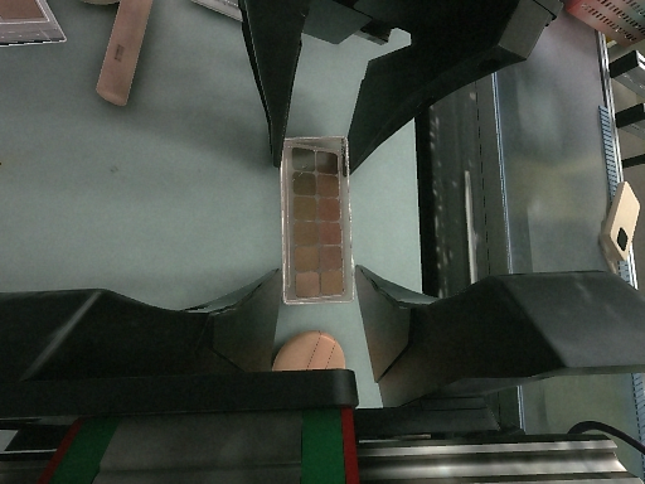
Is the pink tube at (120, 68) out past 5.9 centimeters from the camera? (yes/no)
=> yes
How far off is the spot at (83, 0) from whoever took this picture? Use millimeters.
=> 126 millimeters
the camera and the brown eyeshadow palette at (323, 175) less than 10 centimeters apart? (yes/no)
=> no
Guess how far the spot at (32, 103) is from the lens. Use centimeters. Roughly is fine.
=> 12 centimeters
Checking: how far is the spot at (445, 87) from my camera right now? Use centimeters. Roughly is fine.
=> 10 centimeters
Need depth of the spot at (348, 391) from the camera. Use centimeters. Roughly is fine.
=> 2 centimeters
